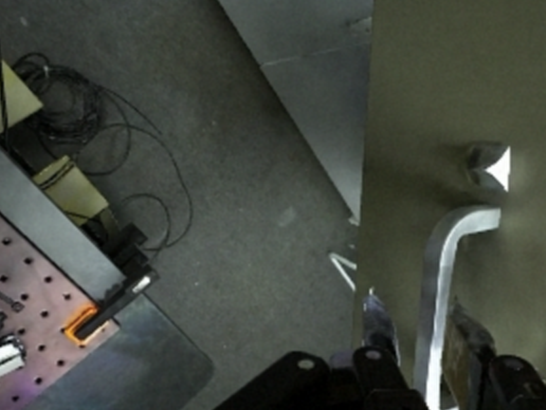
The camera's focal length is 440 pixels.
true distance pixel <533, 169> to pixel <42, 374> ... 49.8 cm
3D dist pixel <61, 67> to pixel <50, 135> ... 15.7 cm
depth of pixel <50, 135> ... 110.8 cm
